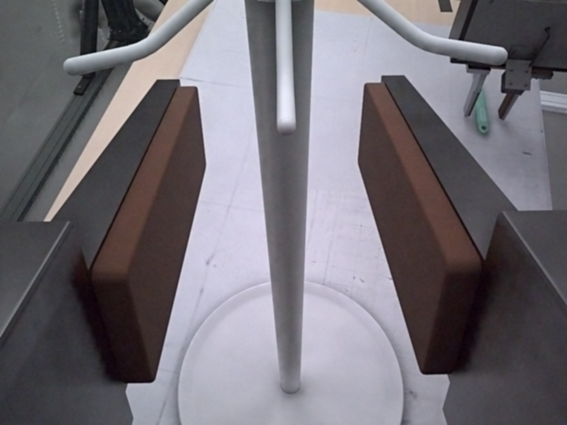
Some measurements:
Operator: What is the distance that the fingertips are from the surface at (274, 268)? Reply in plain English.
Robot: Right now, the surface at (274, 268) is 16.4 cm from the gripper tips.
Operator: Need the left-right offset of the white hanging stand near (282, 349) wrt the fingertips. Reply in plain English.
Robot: I need to move sideways to line up with the white hanging stand near (282, 349), and the move is 0.2 cm right.
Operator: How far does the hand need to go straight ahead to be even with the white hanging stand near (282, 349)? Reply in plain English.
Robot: To be level with the white hanging stand near (282, 349), the gripper must still advance 15.4 cm.
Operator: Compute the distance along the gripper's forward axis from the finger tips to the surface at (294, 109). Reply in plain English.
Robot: Along the gripper's pointing direction, the surface at (294, 109) lies ahead of the fingertips by 0.6 cm.
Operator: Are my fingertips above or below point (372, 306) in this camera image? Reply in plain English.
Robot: In the camera image, the fingertips are above point (372, 306).
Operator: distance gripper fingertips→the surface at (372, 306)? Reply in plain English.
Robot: The surface at (372, 306) lies roughly 44.5 cm from the fingertips.
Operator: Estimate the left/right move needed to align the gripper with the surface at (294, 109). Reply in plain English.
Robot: The lateral move that lines the hand up with the surface at (294, 109) is 0.2 cm right.
